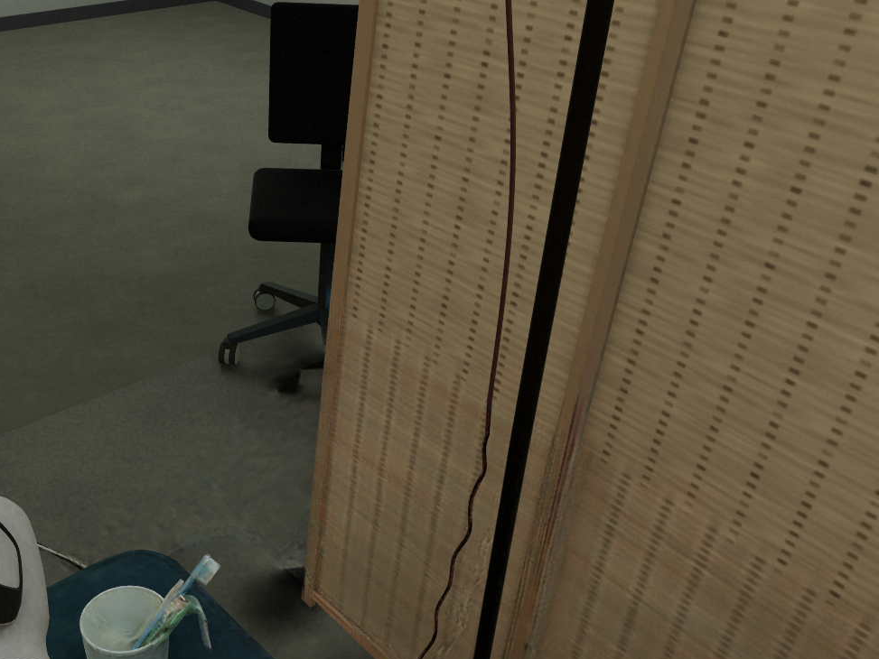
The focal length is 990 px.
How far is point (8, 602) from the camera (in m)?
0.624
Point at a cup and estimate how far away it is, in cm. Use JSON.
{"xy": [126, 617], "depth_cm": 93.4}
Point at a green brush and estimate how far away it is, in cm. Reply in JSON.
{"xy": [154, 636], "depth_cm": 85.7}
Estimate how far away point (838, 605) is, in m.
1.123
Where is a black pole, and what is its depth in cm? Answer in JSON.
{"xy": [565, 189], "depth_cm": 74.4}
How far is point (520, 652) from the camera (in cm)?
158.5
